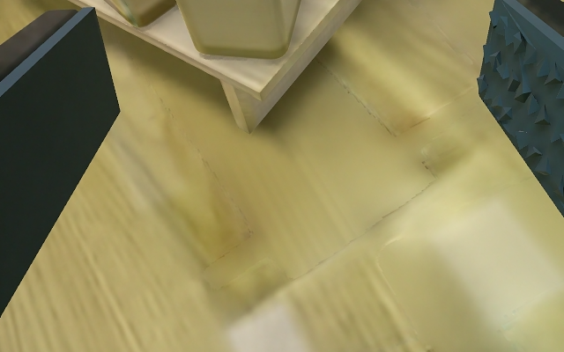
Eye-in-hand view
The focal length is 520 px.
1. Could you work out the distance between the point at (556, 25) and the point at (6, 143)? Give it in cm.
approx 7.3 cm
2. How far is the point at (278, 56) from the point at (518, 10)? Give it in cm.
Estimated: 15.1 cm.
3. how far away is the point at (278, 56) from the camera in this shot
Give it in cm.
The depth is 22.3 cm.
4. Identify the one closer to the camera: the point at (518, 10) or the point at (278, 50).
The point at (518, 10) is closer.
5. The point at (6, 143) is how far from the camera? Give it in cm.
It's about 6.1 cm away.
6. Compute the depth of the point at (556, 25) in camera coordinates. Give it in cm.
I'd say 7.2 cm.
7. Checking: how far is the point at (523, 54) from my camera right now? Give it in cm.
Close to 7.7 cm.
